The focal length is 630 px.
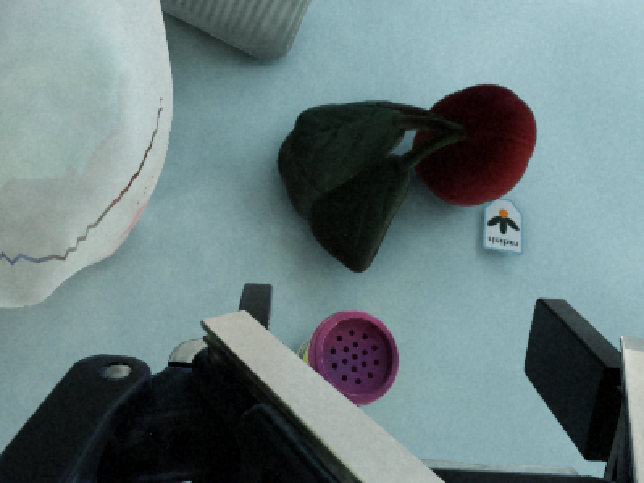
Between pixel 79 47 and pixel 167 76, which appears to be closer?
pixel 79 47

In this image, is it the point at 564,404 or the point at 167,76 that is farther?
the point at 167,76

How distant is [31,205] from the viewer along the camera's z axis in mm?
198

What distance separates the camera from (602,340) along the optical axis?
14.1 cm

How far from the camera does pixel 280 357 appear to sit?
102 mm

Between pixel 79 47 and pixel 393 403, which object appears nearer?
pixel 79 47

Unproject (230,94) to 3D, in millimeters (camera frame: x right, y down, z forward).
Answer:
(-63, -100, 428)

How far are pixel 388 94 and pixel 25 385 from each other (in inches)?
12.39

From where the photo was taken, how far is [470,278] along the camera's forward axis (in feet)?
1.497

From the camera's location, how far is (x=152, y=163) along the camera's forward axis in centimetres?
24.8

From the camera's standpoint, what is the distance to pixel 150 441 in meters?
0.110

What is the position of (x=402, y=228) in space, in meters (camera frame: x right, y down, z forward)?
(0.056, -0.009, 0.448)

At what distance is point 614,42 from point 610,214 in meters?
0.180

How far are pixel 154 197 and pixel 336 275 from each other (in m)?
0.127

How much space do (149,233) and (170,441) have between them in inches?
11.05

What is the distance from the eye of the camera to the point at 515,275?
18.59 inches

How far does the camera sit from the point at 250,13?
0.410 m

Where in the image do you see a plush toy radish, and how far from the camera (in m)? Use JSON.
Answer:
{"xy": [488, 138], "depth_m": 0.412}
